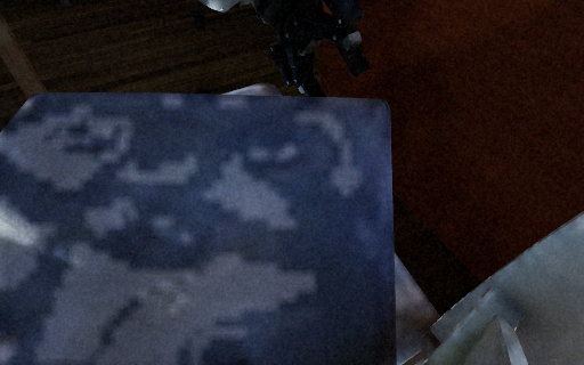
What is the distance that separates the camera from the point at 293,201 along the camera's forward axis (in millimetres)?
304

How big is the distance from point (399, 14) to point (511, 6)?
0.15 m

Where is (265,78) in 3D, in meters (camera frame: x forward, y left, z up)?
(1.428, 0.108, 0.420)

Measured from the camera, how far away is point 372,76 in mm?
530

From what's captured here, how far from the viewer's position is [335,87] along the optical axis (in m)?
0.65

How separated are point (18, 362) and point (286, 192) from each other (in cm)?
21.1

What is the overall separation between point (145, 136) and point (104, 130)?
4.8 cm

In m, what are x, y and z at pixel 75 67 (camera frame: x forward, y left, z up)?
(1.561, 0.950, 0.504)

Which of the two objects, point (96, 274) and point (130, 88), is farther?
point (130, 88)

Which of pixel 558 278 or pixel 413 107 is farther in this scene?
pixel 413 107

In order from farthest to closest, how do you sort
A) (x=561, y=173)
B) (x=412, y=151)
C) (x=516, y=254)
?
(x=412, y=151) → (x=516, y=254) → (x=561, y=173)

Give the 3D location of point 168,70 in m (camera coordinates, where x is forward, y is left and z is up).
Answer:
(1.510, 0.526, 0.478)

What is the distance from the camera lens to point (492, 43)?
1.092 ft

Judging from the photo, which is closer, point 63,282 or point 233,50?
point 63,282

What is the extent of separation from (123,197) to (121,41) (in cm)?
174.0

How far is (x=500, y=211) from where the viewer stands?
15.95 inches

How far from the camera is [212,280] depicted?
0.26 metres

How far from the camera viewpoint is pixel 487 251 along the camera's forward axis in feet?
1.47

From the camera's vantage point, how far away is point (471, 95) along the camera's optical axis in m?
0.38

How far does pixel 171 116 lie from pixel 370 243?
250 millimetres

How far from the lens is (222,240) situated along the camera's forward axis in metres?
0.28

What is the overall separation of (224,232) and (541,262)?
0.686 feet

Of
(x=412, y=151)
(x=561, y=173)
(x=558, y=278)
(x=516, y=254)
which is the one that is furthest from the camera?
(x=412, y=151)
